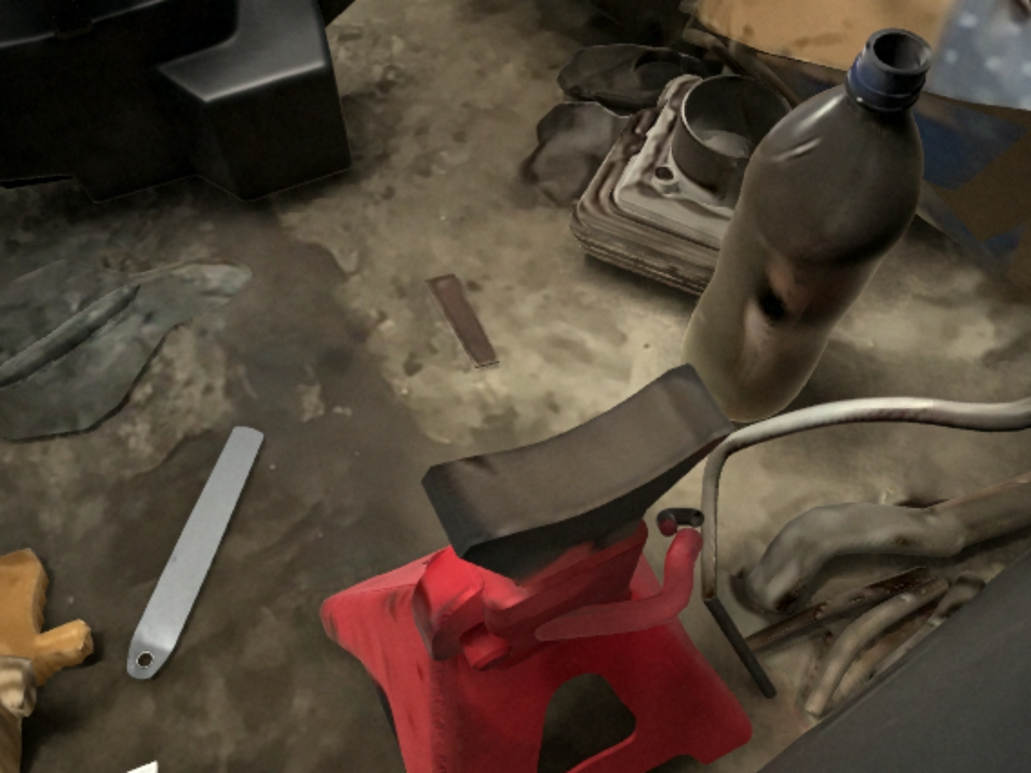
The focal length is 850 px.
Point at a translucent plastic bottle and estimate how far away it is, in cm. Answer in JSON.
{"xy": [770, 289], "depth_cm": 44.5}
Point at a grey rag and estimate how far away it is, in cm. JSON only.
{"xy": [78, 314], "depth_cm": 58.6}
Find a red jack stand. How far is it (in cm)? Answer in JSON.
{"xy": [541, 514], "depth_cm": 24.1}
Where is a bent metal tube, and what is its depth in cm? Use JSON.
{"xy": [991, 420], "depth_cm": 33.9}
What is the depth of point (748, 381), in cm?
52.1
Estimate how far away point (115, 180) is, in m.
0.629
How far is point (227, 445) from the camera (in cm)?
55.8
